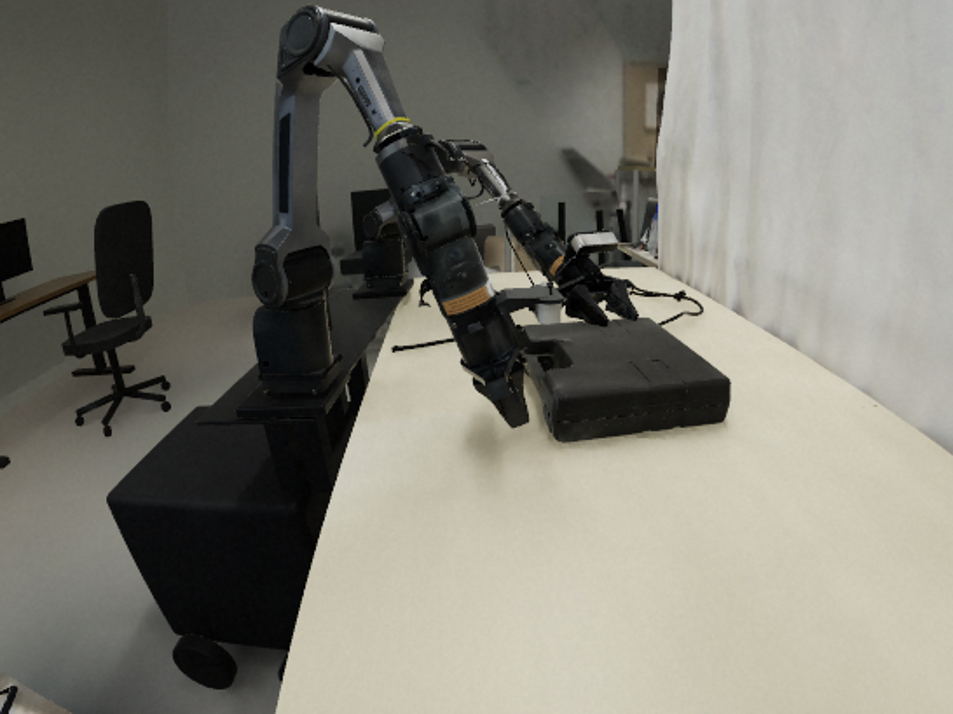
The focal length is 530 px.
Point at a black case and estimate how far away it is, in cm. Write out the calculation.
Pixel: (613, 381)
Edges: (534, 384), (720, 370)
Apparent span = √((720 − 534)² + (384 − 370)²) = 187 px
Real span ≈ 22.2 cm
Depth = focal length × real span / apparent span = 530 × 22.2 / 187 = 62.9 cm
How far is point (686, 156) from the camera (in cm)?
118.7
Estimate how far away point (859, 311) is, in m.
0.677
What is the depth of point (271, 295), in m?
0.562
